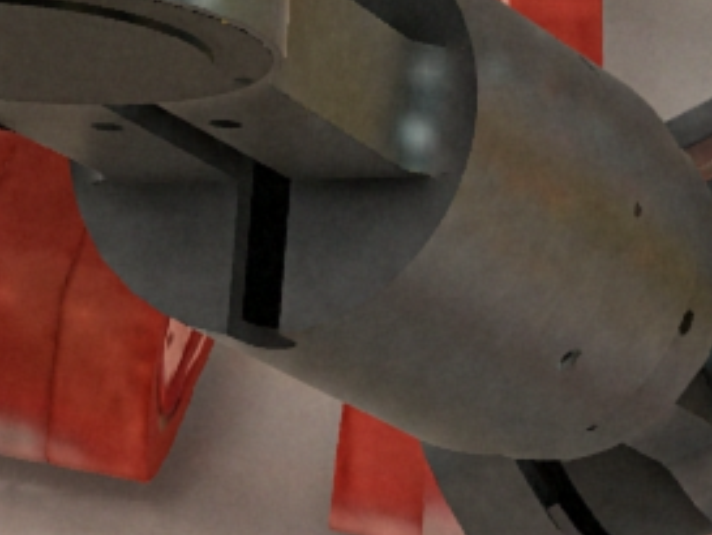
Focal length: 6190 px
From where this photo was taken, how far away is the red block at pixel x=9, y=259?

1.83 m

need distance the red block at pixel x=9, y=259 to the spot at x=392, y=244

0.51 m

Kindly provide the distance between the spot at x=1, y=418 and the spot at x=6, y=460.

0.03 m

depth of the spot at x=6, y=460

1.86 m

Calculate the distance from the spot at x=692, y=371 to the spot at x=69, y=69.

0.28 m

